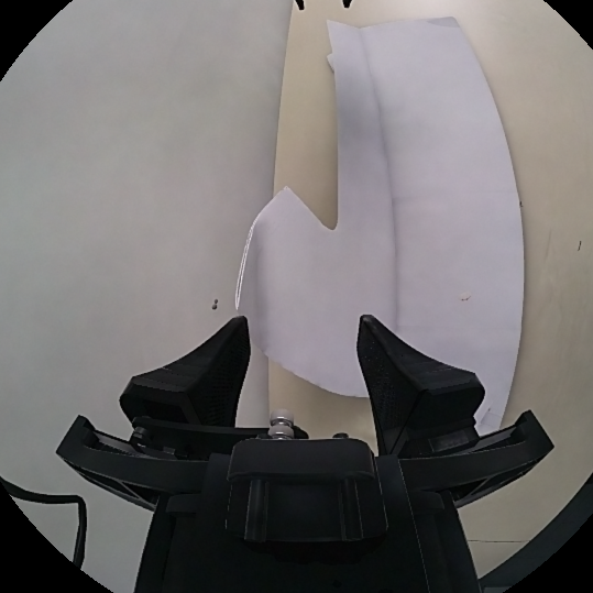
Which sits in front relative to the camera, point <382, 195> or point <324, 430>? Point <382, 195>
In this picture, how far from the camera is point <390, 61>? [cm] About 24.2cm
Estimate the camera's range to point <409, 128>. [cm] About 25.9cm
